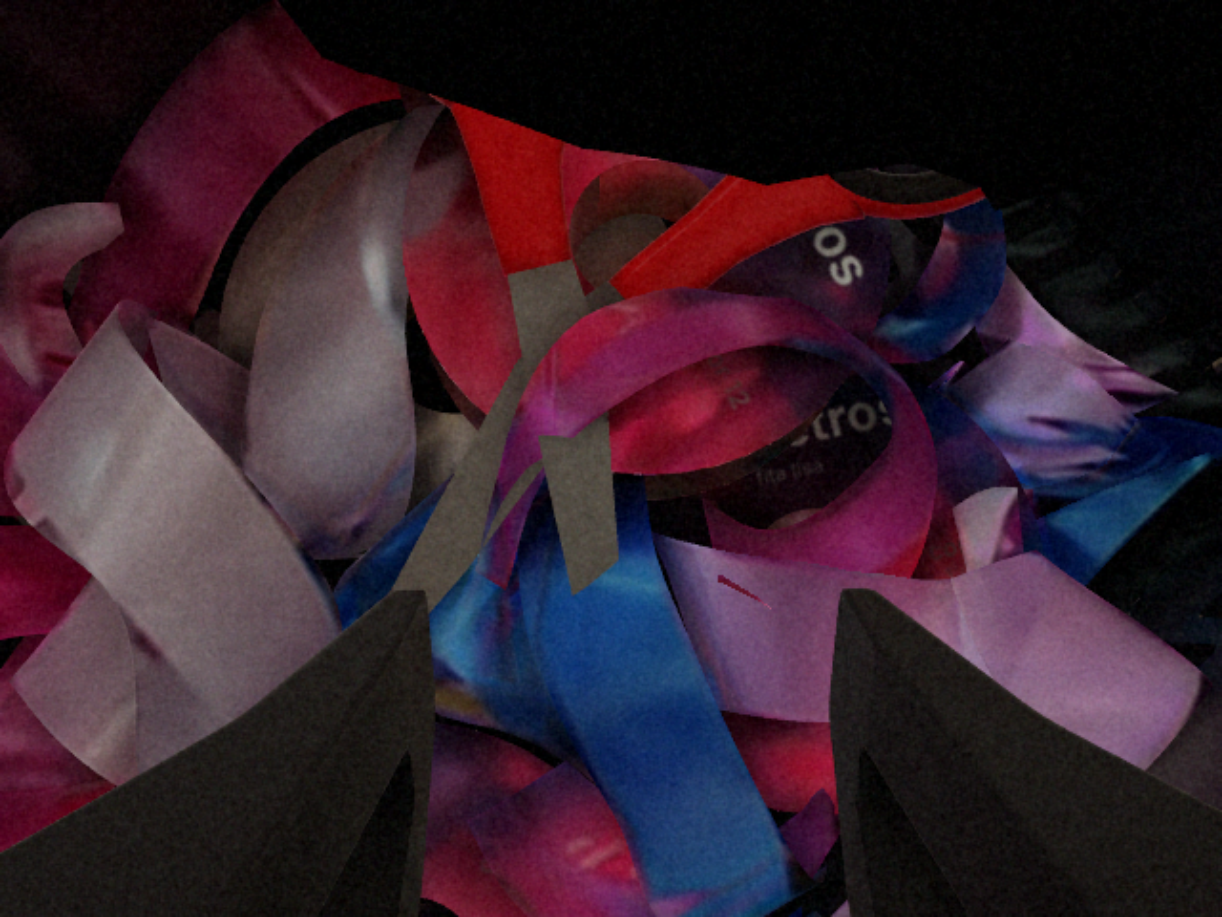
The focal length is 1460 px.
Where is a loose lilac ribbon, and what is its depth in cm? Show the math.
Pixel: (774, 602)
Opposite edges: (767, 717), (929, 428)
Size in pixels = sqrt((929 - 767)^2 + (717 - 428)^2) = 331 px
True size ≈ 7.0 cm
Distance from the camera = focal length * true size / size in pixels = 1460 * 7.0 / 331 = 30.9 cm
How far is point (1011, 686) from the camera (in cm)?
27.4
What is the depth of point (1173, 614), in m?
0.332
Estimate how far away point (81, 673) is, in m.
0.300
